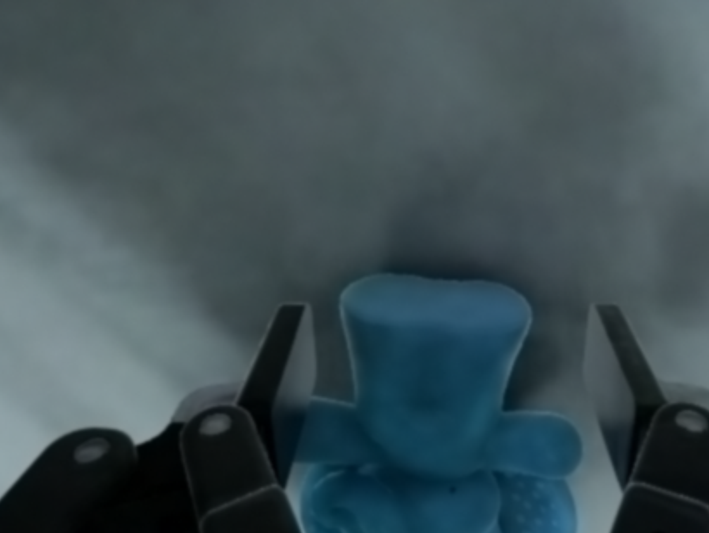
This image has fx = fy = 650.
How far off is the surface at (438, 116) from the surface at (690, 101)? Tell me briefly. Answer: About 5.9 cm.
What's the distance from my viewpoint to the surface at (690, 101)? Tell me briefly. Answer: Approximately 14.0 cm.
From the surface at (431, 303), how far is the surface at (114, 44)? Answer in a sentence. Answer: They're about 9.5 cm apart.
